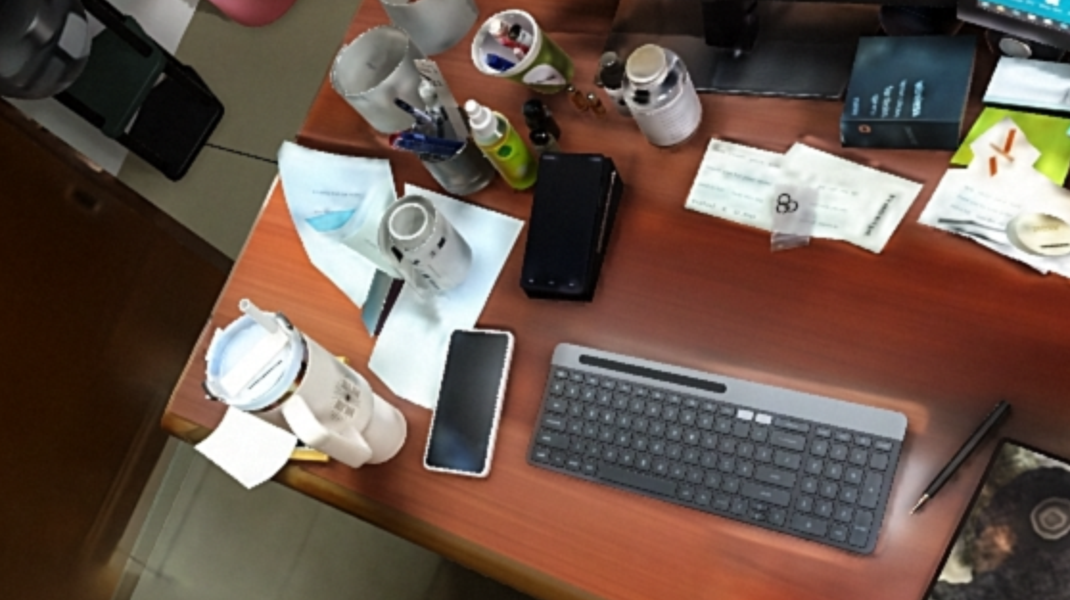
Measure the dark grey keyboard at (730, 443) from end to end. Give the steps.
True size ≈ 35.9 cm
Edge pixels: (543, 394), (891, 486)
Size in the image = sqrt((891 - 543)^2 + (486 - 394)^2) = 360 px
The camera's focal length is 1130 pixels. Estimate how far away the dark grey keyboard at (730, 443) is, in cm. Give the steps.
Distance from the camera = focal length * true size / size in the image = 1130 * 35.9 / 360 = 112.7 cm
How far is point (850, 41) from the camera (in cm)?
117.1
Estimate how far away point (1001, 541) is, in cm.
99.4
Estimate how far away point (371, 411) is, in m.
1.187
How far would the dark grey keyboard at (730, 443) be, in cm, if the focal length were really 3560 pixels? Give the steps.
Distance from the camera = focal length * true size / size in the image = 3560 * 35.9 / 360 = 355.0 cm
